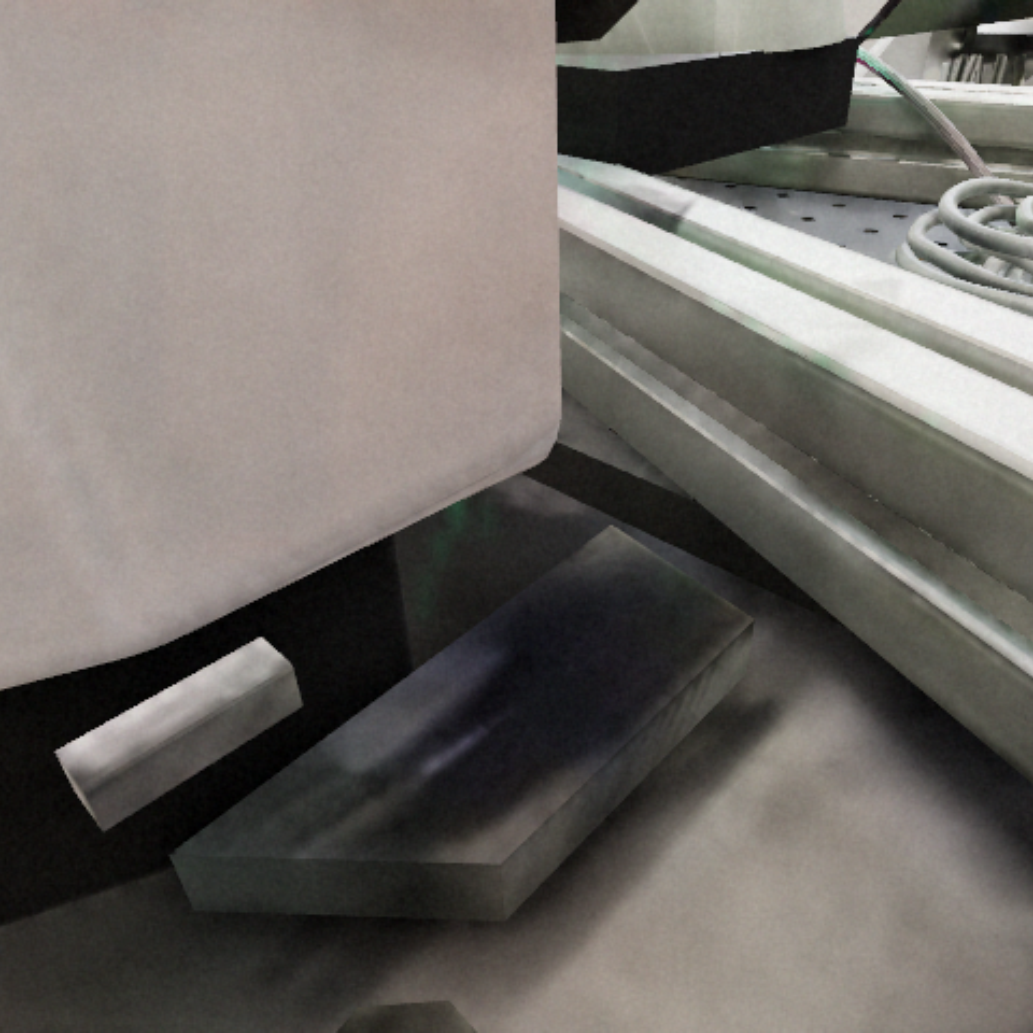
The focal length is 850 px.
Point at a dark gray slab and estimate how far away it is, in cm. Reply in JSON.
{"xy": [425, 810], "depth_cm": 10.7}
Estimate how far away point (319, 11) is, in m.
0.068
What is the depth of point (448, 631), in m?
0.153
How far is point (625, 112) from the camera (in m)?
0.221
